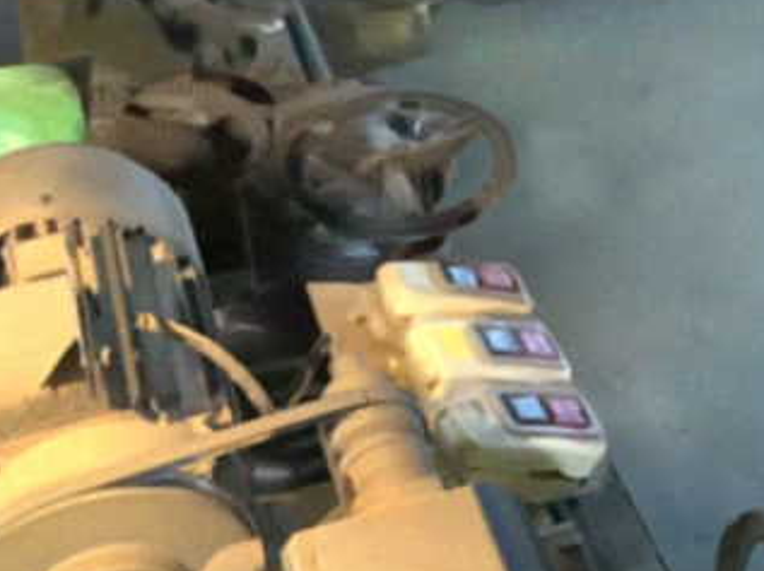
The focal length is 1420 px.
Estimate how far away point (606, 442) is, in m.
0.842
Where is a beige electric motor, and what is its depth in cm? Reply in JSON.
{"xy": [145, 550], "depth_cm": 74.3}
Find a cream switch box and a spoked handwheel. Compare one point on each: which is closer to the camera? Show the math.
Cream switch box: at (396, 283), depth ~ 93.9 cm
Spoked handwheel: at (403, 210), depth ~ 143.7 cm
Comparison: 93.9 < 143.7
Answer: cream switch box
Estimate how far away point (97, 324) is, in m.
0.820
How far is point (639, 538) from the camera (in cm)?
96.4
